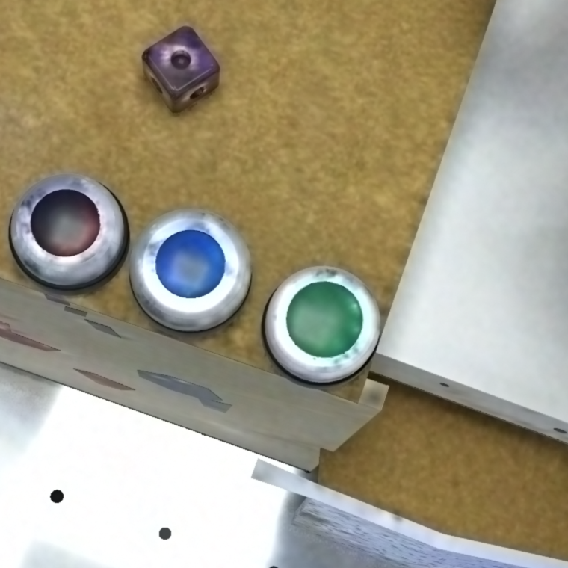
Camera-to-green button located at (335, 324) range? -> Approximately 31 inches.
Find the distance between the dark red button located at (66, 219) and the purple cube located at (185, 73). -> It comes to 4 inches.
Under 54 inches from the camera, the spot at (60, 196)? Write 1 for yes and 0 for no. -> 1
